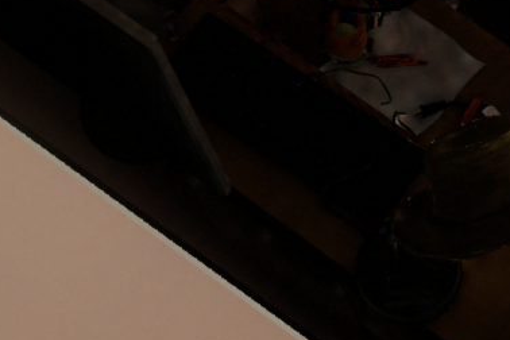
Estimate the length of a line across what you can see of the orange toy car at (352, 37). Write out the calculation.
Actual size ≈ 9.5 cm
Edges: (321, 36), (373, 39)
Apparent size = √((373 − 321)² + (39 − 36)²) = 52 px
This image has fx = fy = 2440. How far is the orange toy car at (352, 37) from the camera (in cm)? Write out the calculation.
Depth = focal length × actual size / apparent size = 2440 × 9.5 / 52 = 445.8 cm
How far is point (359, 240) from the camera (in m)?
3.906
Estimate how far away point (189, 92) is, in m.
3.952
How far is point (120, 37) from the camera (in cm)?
316.7
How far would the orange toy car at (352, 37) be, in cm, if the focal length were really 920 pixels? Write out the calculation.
Depth = focal length × actual size / apparent size = 920 × 9.5 / 52 = 168.1 cm
